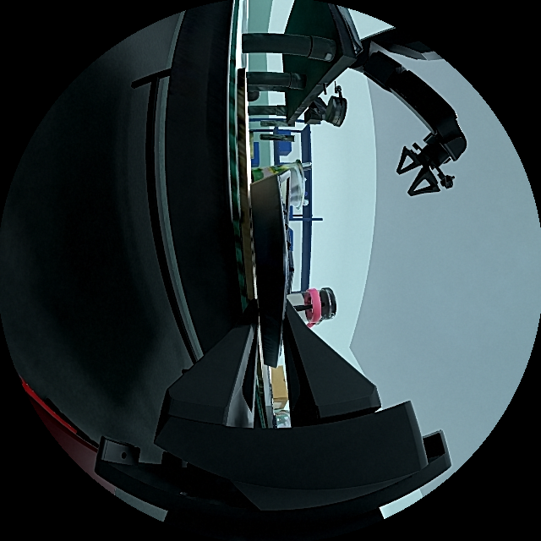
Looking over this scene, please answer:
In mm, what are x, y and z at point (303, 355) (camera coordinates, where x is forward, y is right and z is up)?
(57, 11, -28)

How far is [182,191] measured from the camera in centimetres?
9.9

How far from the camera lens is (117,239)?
0.78m

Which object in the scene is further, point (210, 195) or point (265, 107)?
point (265, 107)

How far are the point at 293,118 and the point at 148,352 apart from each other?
1.41 meters

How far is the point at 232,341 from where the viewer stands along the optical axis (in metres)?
0.07

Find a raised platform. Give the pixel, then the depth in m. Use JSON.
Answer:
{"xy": [304, 59], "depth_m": 0.179}

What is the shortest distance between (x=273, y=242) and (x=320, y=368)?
5.0 centimetres

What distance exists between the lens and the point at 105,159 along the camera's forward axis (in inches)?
22.84

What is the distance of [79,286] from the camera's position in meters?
0.50

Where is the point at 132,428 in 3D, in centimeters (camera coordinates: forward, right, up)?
(56.9, -75.8, -86.5)

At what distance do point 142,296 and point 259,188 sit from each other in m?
1.24

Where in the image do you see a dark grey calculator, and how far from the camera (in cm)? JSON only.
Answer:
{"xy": [281, 270], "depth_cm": 6.7}

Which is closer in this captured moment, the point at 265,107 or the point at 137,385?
the point at 265,107

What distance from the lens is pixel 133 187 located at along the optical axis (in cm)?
89.1

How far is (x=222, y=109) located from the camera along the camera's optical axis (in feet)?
0.27

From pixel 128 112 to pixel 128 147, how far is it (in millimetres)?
256

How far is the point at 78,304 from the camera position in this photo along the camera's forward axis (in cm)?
48.1

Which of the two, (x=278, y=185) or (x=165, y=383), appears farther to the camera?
(x=165, y=383)
